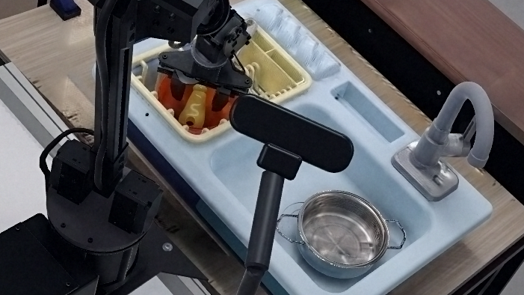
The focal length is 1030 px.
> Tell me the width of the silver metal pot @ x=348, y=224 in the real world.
approx. 9.9cm
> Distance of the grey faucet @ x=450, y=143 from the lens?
approx. 113.2cm
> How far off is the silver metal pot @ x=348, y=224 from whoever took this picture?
approx. 113.5cm
